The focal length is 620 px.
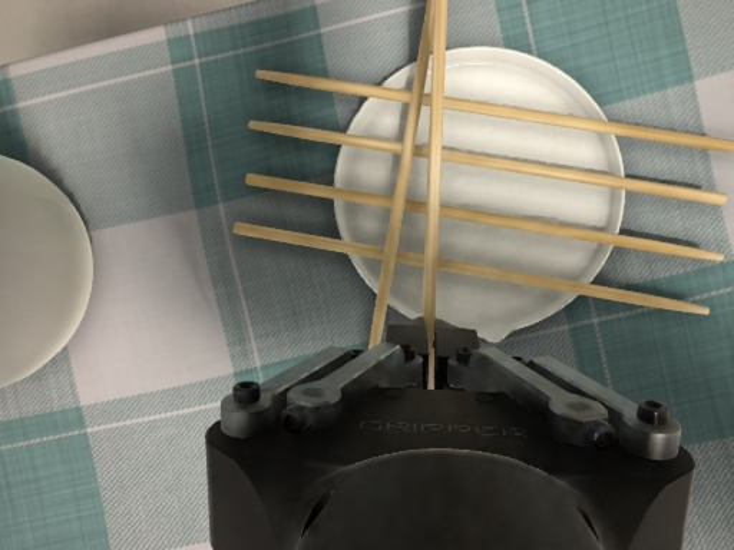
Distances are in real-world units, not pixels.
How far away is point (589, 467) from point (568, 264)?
0.551 feet

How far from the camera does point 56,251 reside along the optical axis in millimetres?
249

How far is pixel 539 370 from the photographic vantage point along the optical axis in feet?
0.469

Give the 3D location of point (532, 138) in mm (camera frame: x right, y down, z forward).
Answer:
(72, -60, 268)

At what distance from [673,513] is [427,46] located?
20.0 centimetres

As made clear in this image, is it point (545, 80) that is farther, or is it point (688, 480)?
point (545, 80)

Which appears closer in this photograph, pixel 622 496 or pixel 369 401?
pixel 622 496

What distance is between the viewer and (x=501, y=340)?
26.0 centimetres

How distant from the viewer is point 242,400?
11.7 centimetres

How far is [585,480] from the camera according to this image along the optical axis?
10.6 centimetres

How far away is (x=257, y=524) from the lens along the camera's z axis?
0.109 m

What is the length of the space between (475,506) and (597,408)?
52 mm

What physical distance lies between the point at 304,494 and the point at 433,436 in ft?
0.099

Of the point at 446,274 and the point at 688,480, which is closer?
the point at 688,480

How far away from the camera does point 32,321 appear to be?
0.778ft

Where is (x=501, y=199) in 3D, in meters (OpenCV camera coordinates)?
(0.058, -0.033, 0.269)

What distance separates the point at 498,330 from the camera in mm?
264
